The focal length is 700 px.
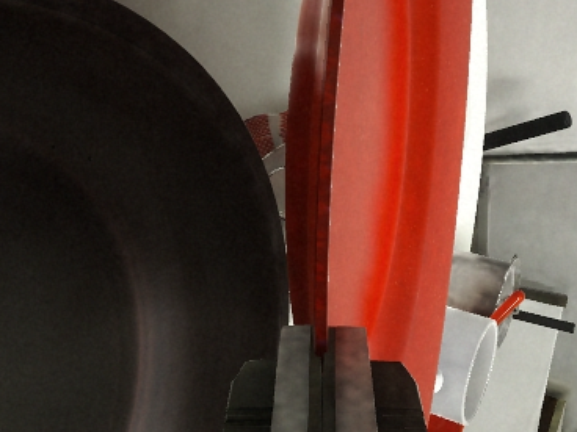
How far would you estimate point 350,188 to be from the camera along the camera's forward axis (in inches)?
7.97

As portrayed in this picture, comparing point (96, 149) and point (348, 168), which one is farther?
point (96, 149)

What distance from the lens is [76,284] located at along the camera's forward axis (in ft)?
0.89

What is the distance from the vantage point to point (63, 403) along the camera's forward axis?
280 mm

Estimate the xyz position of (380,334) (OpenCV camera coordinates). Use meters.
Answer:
(0.035, 0.045, 0.268)

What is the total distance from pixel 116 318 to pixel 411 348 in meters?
0.12

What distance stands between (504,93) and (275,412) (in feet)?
4.06

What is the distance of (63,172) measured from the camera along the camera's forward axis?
0.831ft

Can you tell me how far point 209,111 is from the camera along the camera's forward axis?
235 millimetres

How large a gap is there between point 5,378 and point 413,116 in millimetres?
189

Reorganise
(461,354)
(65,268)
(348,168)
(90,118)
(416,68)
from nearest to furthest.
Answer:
(348,168) → (90,118) → (65,268) → (416,68) → (461,354)

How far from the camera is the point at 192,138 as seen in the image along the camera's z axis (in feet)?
0.84

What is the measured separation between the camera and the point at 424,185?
310mm

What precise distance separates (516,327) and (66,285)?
144.8cm

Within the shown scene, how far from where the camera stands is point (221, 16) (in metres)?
0.32

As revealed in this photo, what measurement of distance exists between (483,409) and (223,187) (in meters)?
1.49

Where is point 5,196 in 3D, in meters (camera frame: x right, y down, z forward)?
(-0.092, -0.006, 0.235)

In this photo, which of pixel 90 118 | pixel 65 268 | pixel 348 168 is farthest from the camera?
pixel 65 268

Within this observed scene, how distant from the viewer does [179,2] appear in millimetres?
293

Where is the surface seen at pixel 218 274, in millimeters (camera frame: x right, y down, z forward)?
(-30, 25, 307)

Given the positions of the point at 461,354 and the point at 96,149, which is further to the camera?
the point at 461,354

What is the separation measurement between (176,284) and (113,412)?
0.06 metres

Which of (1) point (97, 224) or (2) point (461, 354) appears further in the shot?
(2) point (461, 354)
